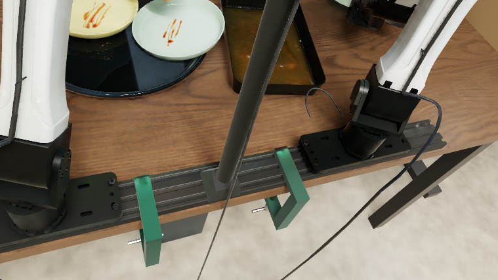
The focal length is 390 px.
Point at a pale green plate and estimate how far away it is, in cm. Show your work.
Pixel: (196, 35)
Edges: (132, 27), (224, 27)
Span in pixels = 224 - 132 = 92 px
Actual span ≈ 18.5 cm
Depth = focal length × actual span / span in pixels = 390 × 18.5 / 92 = 78.4 cm
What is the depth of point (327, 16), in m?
0.95
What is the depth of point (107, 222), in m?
0.52
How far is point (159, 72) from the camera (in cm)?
73.7
